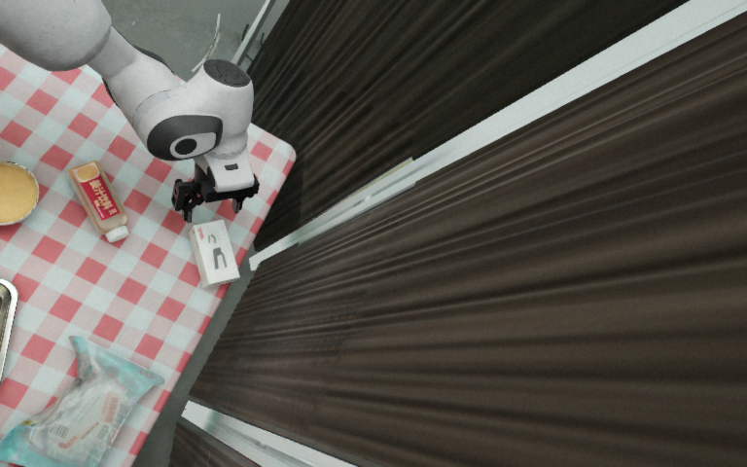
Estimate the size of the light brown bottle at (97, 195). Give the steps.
True size ≈ 13.7 cm
Opposite edges: (80, 164), (115, 228)
Size in pixels = sqrt((115 - 80)^2 + (228 - 164)^2) = 73 px
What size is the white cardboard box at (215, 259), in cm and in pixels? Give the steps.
True size ≈ 12.8 cm
Opposite edges: (205, 222), (222, 283)
Size in pixels = sqrt((222 - 205)^2 + (283 - 222)^2) = 63 px
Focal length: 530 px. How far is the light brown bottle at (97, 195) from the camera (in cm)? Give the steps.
Depth = focal length * true size / size in pixels = 530 * 13.7 / 73 = 99.5 cm
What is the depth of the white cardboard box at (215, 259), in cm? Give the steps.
Depth = focal length * true size / size in pixels = 530 * 12.8 / 63 = 107.7 cm
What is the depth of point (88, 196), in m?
1.003
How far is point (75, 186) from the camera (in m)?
1.004
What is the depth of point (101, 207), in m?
1.009
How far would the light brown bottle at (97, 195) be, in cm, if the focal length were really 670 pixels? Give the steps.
Depth = focal length * true size / size in pixels = 670 * 13.7 / 73 = 125.7 cm
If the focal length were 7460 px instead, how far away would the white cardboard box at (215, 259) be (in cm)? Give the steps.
Depth = focal length * true size / size in pixels = 7460 * 12.8 / 63 = 1515.7 cm
